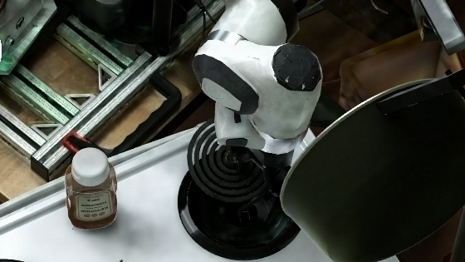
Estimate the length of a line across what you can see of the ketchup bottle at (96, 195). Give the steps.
Real span ≈ 7.2 cm
Edge pixels: (66, 197), (116, 194)
Apparent span = √((116 − 66)² + (197 − 194)²) = 50 px
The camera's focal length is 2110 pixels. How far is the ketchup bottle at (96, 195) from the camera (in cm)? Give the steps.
Depth = focal length × real span / apparent span = 2110 × 7.2 / 50 = 303.8 cm
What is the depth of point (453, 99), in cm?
217.6
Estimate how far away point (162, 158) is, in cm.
318.4
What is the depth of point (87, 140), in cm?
336.3
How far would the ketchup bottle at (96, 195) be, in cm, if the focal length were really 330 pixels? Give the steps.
Depth = focal length × real span / apparent span = 330 × 7.2 / 50 = 47.5 cm
